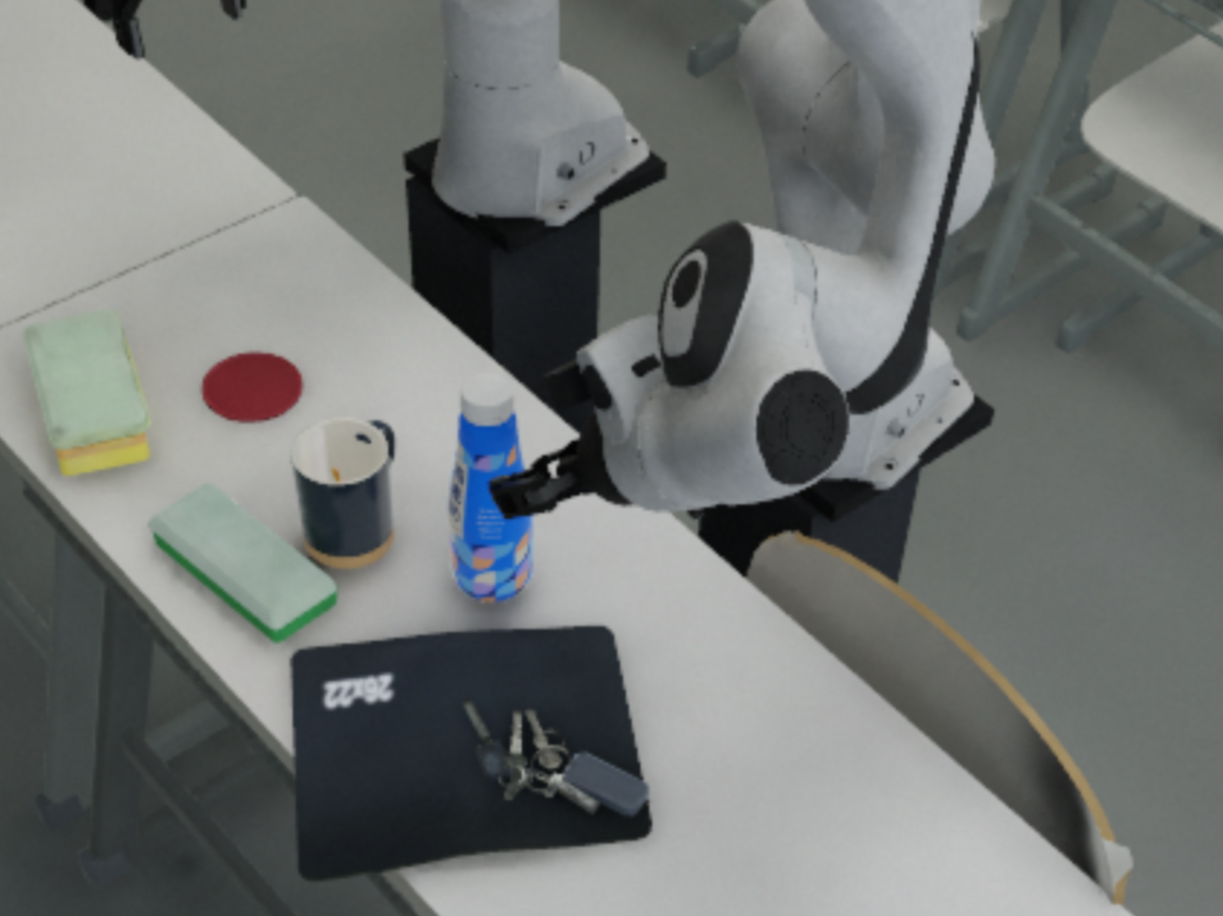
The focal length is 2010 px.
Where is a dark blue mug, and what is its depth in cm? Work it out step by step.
Position in the image: (346, 529)
Endpoints: (343, 417), (343, 567)
Span in pixels = 567 - 417 = 150 px
Actual span ≈ 12.4 cm
Distance = focal length × actual span / span in pixels = 2010 × 12.4 / 150 = 166.2 cm
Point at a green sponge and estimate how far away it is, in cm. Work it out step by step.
Position in the image: (256, 560)
Endpoints: (216, 593), (269, 529)
Span in pixels = √((269 - 216)² + (593 - 529)²) = 83 px
Actual span ≈ 6.8 cm
Distance = focal length × actual span / span in pixels = 2010 × 6.8 / 83 = 164.7 cm
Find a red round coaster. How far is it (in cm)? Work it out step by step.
Position in the image: (236, 381)
Endpoints: (203, 386), (303, 386)
Span in pixels = 303 - 203 = 100 px
Actual span ≈ 8.9 cm
Distance = focal length × actual span / span in pixels = 2010 × 8.9 / 100 = 178.9 cm
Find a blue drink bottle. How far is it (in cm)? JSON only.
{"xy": [488, 569], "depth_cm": 163.1}
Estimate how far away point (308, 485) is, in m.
1.613
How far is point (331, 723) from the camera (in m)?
1.574
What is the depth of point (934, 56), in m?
1.249
